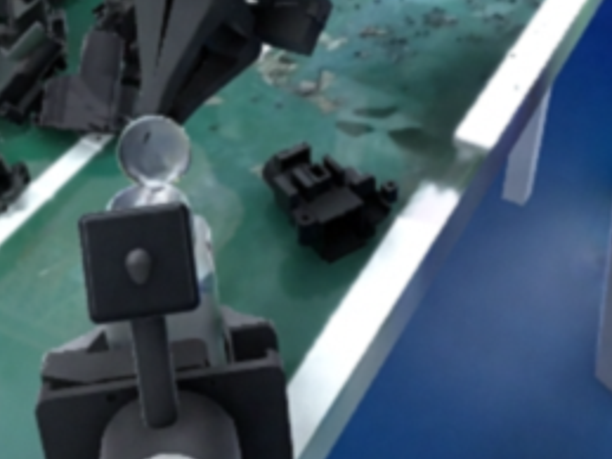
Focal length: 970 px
Q: Estimate the true distance between the spot at pixel 10,88 and the black moulding at 17,86.
A: I get 0.2 inches.
Q: If I'm looking through this camera, how far away is the black moulding at 17,86?
A: Its depth is about 26.6 inches.
Q: Depth to the spot at pixel 216,443, please.
A: Depth: 14.9 inches.
Q: Which has the lower depth value, the spot at pixel 12,93 or the spot at pixel 180,334?
A: Looks like the spot at pixel 180,334.
Q: what depth is the spot at pixel 152,377 at
A: Maybe 14.6 inches.
Q: Compute the depth of the spot at pixel 161,72 in camera coordinates.
A: 17.4 inches.
Q: The spot at pixel 310,218 closer than 10 inches to the lens?
A: nope
Q: What is the depth value of the spot at pixel 10,88?
A: Looks like 26.5 inches.
